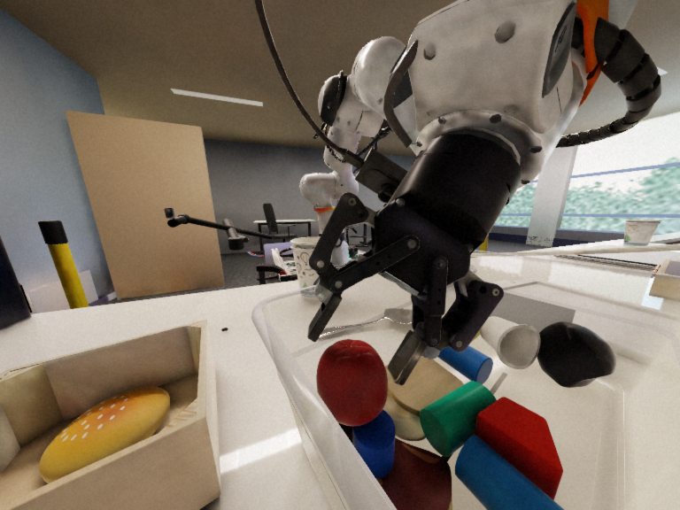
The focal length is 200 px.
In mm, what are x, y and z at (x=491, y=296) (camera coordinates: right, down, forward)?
(112, 30, 146)

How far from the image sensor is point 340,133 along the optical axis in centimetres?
62.5

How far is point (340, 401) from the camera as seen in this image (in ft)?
0.41

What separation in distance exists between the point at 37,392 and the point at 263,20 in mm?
335

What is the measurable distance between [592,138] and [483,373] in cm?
25.1

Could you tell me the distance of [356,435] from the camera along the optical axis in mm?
131

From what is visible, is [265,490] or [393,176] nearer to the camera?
[265,490]

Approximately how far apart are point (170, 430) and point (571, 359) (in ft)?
1.07

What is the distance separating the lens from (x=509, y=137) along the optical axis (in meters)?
0.12

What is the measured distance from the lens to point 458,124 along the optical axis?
130mm

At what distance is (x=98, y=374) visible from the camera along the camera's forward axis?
179mm

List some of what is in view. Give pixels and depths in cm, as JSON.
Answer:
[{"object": "toy tomato", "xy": [346, 382], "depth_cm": 12.6}, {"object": "black rounded toy", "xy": [575, 351], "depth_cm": 18.7}, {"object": "blue cylinder", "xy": [476, 462], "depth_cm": 12.0}, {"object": "paper cup", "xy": [641, 238], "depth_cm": 86.1}, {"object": "white container", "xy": [516, 355], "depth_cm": 23.4}]

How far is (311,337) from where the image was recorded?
0.457ft

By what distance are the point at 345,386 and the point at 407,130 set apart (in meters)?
0.26

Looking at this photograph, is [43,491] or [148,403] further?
[148,403]

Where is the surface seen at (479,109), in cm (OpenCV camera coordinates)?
(8.2, -8.6, 11.6)

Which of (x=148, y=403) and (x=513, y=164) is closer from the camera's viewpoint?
(x=513, y=164)

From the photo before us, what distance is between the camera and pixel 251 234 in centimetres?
96.4
